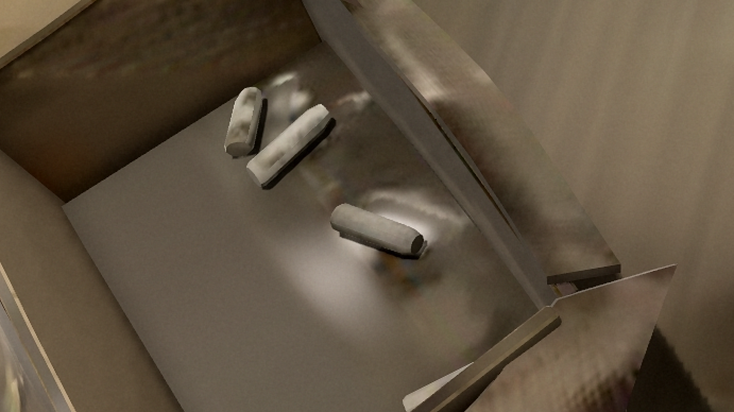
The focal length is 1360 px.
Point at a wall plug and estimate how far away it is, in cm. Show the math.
Location: (389, 230)
Opposite edges: (331, 213), (421, 246)
Size in pixels = sqrt((421 - 331)^2 + (246 - 213)^2) = 96 px
Actual size: about 2.2 cm
Depth = focal length * actual size / size in pixels = 1360 * 2.2 / 96 = 31.2 cm
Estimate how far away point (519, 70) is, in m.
0.330
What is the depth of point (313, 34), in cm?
33.6
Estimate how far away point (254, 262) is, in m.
0.310
